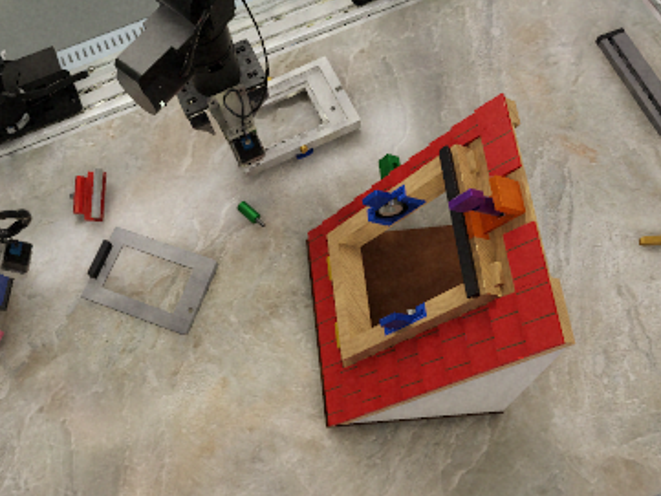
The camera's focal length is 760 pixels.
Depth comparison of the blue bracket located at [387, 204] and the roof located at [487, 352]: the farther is the blue bracket.
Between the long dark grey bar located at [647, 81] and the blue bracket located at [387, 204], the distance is 17 in.
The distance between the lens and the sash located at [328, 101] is 39 in.
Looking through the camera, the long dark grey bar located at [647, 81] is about 40 in away.
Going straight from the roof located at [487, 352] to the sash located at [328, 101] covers 18 in.
